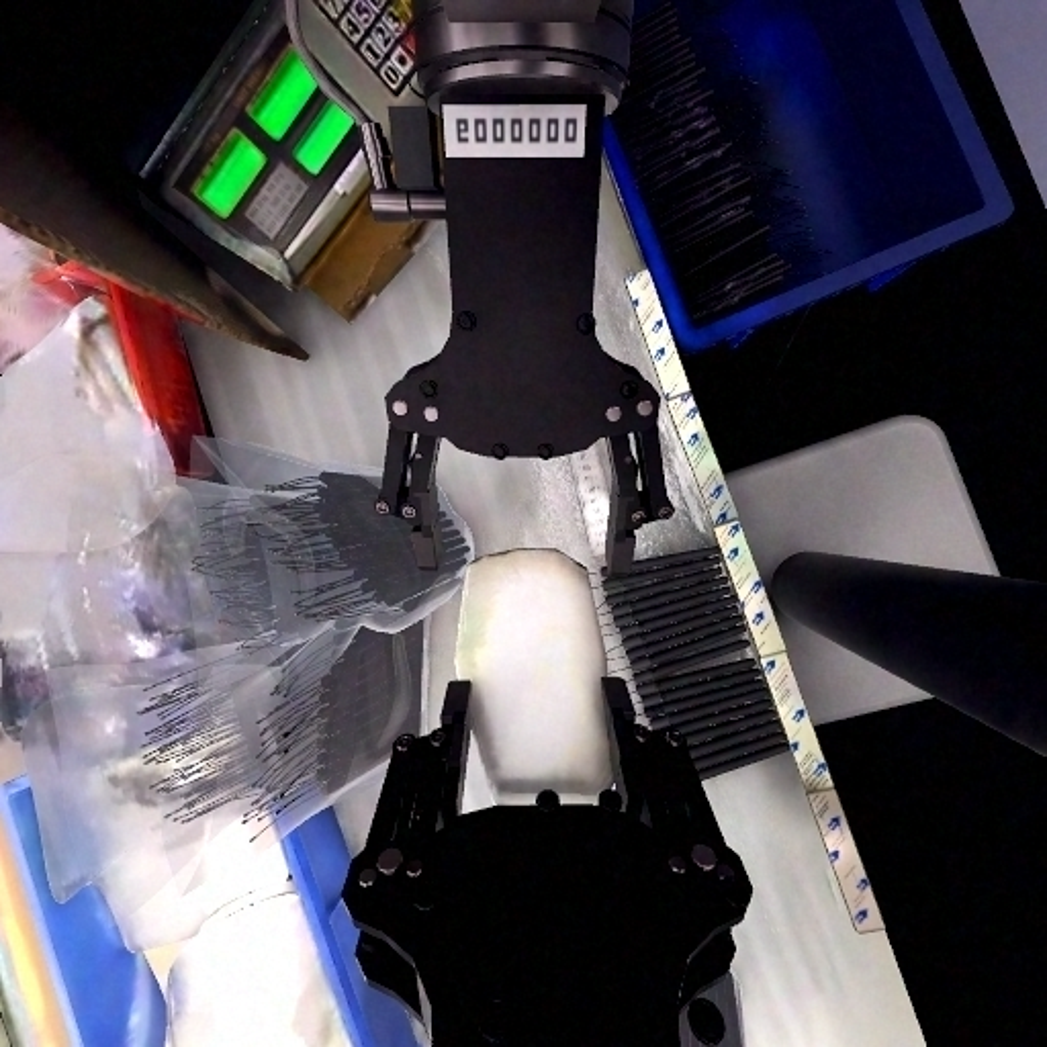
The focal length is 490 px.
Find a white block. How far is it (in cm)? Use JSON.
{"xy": [518, 604], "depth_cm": 20.1}
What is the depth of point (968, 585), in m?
0.431
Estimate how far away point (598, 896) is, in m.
0.105
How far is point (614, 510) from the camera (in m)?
0.185
